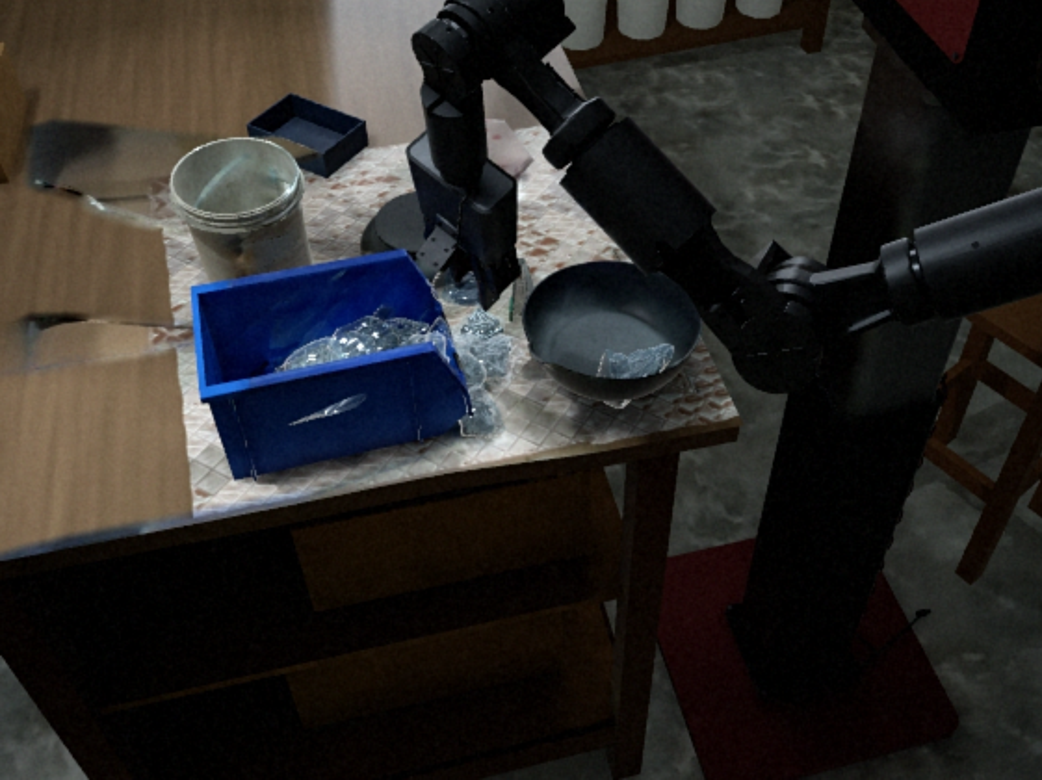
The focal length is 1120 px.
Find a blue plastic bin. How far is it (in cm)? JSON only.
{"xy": [416, 389], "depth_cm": 110.8}
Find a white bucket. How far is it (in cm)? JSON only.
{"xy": [236, 205], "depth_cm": 128.3}
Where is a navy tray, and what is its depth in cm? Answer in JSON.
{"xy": [294, 130], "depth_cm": 153.8}
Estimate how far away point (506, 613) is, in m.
1.494
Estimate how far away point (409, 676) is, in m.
1.727
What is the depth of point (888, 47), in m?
1.176
